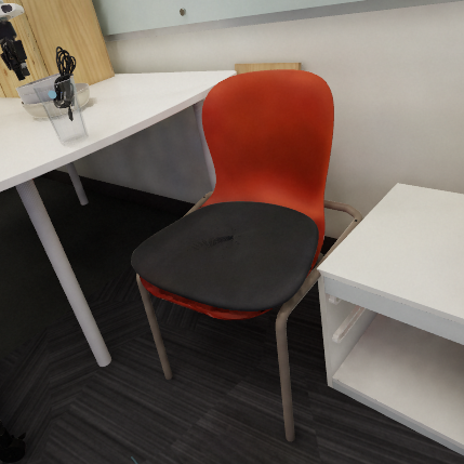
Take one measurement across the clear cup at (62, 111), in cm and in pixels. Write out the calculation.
Real size ≈ 7.8 cm
Edge pixels: (47, 115), (80, 107)
Size in pixels = √((80 − 47)² + (115 − 107)²) = 34 px
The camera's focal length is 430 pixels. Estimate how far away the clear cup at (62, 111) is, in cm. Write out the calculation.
Depth = focal length × real size / size in pixels = 430 × 7.8 / 34 = 98.6 cm
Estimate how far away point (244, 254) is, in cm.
100.7
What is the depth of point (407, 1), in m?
1.045
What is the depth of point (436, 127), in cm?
115.4
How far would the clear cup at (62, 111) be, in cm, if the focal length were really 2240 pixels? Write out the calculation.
Depth = focal length × real size / size in pixels = 2240 × 7.8 / 34 = 513.9 cm
